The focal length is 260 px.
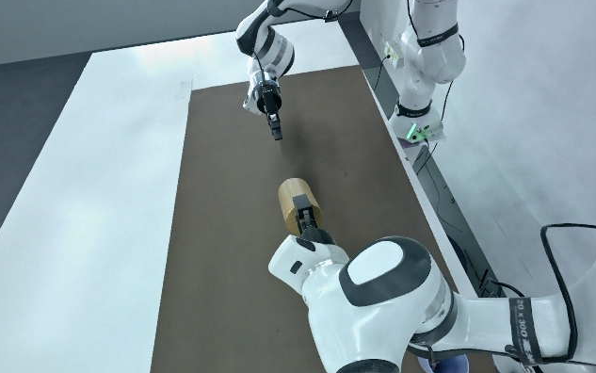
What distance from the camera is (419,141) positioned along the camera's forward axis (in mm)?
1105

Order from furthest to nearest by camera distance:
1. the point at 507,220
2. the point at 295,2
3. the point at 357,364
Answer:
the point at 507,220
the point at 295,2
the point at 357,364

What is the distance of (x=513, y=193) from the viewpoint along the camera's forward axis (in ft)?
3.956

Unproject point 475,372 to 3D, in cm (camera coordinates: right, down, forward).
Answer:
(39.8, 41.6, 59.5)

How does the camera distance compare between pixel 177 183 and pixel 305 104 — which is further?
pixel 305 104

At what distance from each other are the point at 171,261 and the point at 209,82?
2.823 feet

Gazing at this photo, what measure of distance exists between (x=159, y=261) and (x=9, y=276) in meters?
0.465

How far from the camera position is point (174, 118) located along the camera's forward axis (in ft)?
3.745

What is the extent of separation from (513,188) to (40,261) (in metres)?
1.833

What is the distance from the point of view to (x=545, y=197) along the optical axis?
41.48 inches

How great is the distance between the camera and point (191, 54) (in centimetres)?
140.7

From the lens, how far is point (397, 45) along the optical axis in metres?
1.985

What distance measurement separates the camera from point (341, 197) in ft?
2.859

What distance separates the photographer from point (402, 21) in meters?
1.972

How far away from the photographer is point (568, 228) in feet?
3.227

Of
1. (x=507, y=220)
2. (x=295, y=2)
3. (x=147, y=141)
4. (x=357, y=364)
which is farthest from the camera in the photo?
(x=507, y=220)

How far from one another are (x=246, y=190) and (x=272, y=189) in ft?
0.302

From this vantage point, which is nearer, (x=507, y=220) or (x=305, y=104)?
(x=305, y=104)

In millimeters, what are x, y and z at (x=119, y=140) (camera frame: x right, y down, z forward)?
(-740, -189, 1091)

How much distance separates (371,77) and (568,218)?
70.38 inches

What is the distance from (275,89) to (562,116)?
102.0 cm

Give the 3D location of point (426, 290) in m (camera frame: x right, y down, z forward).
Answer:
(0.137, 0.112, 0.285)

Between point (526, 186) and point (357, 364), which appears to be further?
point (526, 186)
